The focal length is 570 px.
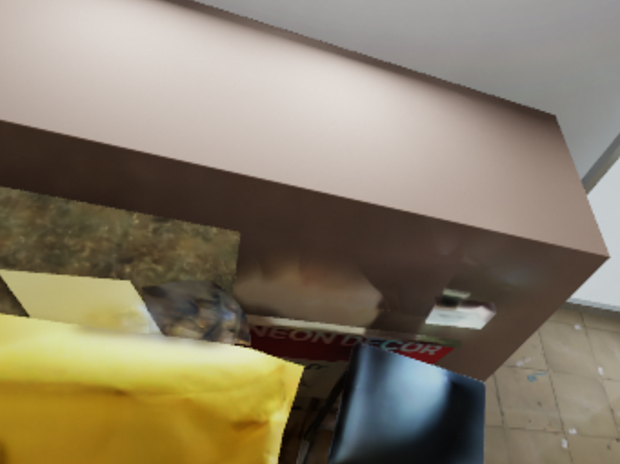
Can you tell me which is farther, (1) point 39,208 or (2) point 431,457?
(2) point 431,457

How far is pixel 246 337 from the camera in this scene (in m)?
0.994

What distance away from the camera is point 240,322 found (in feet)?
3.294

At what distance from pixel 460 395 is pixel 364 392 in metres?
0.272

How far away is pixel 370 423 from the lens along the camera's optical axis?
1333 mm

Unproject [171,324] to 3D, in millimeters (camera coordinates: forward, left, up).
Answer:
(972, 217, -156)

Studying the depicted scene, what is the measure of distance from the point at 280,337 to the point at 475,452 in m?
0.584

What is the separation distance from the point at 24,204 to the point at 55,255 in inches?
4.76

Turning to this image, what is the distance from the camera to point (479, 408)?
143.2 centimetres

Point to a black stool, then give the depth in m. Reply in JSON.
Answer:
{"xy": [419, 437], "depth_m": 1.330}

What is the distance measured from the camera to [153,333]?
38.11 inches

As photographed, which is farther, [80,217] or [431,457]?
[431,457]

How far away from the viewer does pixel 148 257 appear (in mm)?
1071

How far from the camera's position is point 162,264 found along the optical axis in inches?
42.02

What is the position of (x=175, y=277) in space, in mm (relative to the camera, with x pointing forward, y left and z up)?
(1056, 228, -85)

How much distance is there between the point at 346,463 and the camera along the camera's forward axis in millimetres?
1258

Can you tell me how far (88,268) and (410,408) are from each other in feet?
2.623

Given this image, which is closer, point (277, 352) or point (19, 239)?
point (19, 239)
